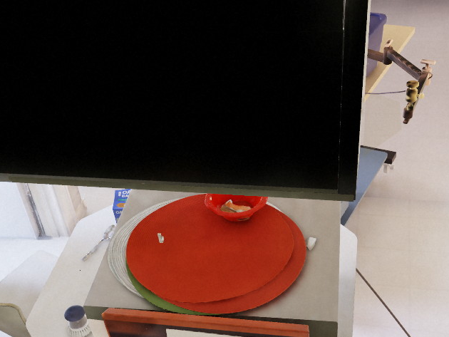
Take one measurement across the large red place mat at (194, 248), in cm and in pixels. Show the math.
Actual span ≈ 39.1 cm
Edges: (126, 248), (293, 248)
Apparent span = 293 − 126 = 167 px
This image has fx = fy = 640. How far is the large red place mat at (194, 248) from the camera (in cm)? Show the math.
Distance from the camera = focal length × actual span / apparent span = 640 × 39.1 / 167 = 149.8 cm
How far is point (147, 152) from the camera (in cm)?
101.9
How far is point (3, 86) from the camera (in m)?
1.008
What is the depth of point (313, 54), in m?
0.836
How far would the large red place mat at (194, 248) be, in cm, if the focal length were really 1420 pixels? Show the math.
Distance from the camera = focal length × actual span / apparent span = 1420 × 39.1 / 167 = 332.5 cm
